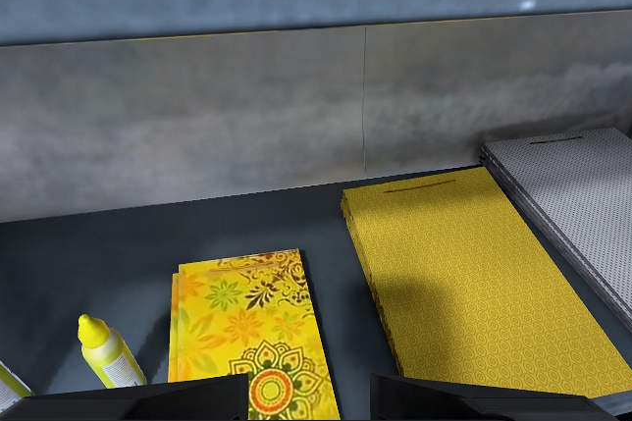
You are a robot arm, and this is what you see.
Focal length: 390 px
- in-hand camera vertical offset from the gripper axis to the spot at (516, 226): Up 29 millimeters.
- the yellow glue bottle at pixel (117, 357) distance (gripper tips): 262 millimeters.
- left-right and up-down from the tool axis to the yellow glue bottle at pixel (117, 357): Left 159 millimeters, then down 68 millimeters.
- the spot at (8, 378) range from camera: 327 millimeters.
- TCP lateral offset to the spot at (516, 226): Right 255 millimeters.
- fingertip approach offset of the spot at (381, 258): 338 millimeters.
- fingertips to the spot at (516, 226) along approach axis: 361 millimeters.
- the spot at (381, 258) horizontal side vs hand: Right.
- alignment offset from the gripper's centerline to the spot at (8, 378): Left 256 millimeters, then down 89 millimeters.
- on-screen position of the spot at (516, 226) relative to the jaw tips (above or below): Above.
